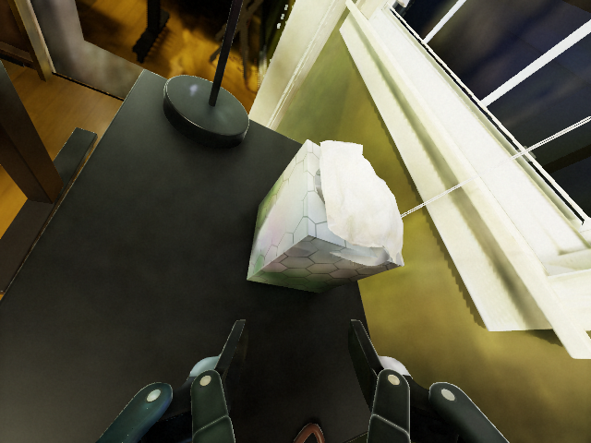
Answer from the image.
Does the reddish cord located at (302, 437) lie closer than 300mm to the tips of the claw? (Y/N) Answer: Y
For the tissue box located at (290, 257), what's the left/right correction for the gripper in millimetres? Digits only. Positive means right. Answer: -6
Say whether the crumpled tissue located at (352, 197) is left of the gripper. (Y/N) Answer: N
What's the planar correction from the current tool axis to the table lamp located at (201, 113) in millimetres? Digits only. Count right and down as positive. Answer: -132, -196
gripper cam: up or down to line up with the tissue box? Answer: up
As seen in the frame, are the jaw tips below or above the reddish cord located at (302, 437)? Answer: above
